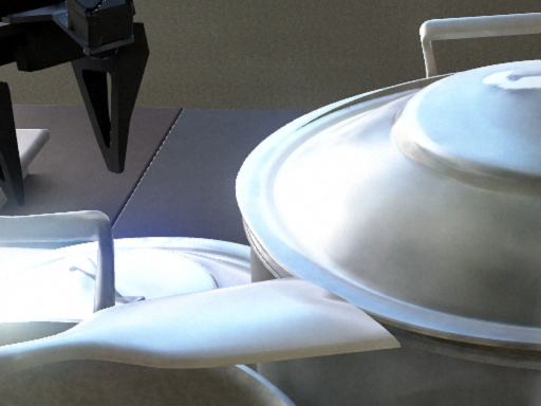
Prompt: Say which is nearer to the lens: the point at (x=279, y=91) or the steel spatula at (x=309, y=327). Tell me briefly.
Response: The steel spatula at (x=309, y=327), I think.

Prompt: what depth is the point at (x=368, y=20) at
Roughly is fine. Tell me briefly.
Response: Approximately 217 cm.

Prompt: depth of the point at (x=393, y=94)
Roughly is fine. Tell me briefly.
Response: Close to 71 cm.

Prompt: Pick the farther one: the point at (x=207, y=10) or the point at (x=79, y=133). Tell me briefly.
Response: the point at (x=207, y=10)

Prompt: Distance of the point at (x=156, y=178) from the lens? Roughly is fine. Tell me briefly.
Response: 150 cm from the camera.

